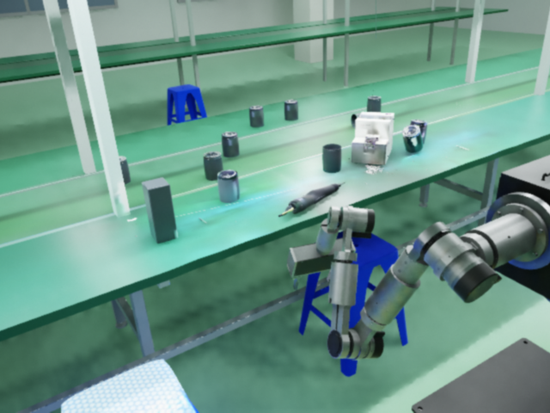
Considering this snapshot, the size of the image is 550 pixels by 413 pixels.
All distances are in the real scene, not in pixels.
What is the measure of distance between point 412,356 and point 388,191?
0.761 metres

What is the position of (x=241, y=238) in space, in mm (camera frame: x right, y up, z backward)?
(-94, -92, -1368)

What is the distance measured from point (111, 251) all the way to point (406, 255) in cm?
81.9

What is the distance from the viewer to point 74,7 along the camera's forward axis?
1.257m

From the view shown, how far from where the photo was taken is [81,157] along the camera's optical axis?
6.069 feet

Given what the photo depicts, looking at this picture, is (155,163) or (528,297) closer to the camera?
(155,163)

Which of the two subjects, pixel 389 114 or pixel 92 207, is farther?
pixel 389 114

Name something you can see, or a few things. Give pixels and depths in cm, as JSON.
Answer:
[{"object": "tall dark grey box", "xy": [161, 212], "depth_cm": 133.0}, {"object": "dark grey cylinder", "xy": [210, 164], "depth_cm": 174.9}, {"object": "black handheld screwdriver", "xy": [326, 191], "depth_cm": 156.2}, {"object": "white screw feeder box", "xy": [379, 131], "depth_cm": 181.4}]

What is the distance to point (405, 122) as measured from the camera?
7.592 ft

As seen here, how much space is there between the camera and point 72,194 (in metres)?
1.730

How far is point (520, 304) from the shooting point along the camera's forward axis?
221.4cm

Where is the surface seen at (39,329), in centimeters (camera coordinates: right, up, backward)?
(-108.4, -56.3, -221.5)

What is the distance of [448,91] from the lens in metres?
2.820

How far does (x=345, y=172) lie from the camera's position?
1.770 metres

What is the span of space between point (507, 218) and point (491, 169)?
1863mm

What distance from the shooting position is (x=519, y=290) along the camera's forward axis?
2.305 metres

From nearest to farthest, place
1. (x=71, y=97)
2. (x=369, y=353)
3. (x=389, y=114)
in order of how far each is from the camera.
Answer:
(x=369, y=353) → (x=71, y=97) → (x=389, y=114)

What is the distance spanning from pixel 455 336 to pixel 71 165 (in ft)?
5.754
